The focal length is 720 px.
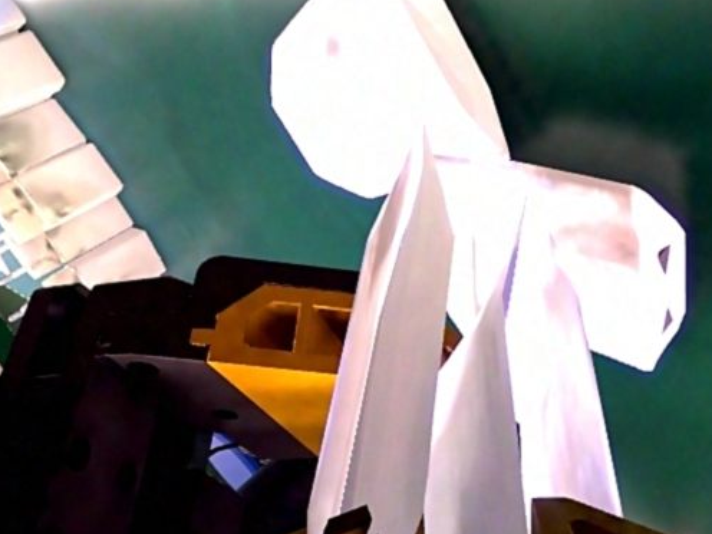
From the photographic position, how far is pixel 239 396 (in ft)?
0.533

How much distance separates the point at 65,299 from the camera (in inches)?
6.72

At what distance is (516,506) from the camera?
88 millimetres

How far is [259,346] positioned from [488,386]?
0.224 feet

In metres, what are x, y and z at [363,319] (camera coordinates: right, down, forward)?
(0.001, 0.007, 0.096)

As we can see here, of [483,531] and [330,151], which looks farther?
[330,151]

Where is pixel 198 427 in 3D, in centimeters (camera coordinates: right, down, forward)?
(-3.6, 3.8, 18.1)

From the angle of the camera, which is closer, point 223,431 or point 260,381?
point 260,381

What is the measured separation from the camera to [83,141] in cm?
52.7

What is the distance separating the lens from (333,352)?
164 millimetres

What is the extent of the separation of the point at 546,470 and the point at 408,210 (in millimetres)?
50

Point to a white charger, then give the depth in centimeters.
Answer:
[66, 175], 51.2 centimeters

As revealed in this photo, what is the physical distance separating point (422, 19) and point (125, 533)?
0.559 feet

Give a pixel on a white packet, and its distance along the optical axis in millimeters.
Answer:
(481, 406), 102 millimeters

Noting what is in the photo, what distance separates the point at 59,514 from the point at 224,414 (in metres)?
0.044

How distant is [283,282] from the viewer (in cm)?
15.9

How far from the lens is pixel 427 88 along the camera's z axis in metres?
0.230

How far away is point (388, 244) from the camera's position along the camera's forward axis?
106 millimetres

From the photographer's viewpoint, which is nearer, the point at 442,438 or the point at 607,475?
the point at 607,475
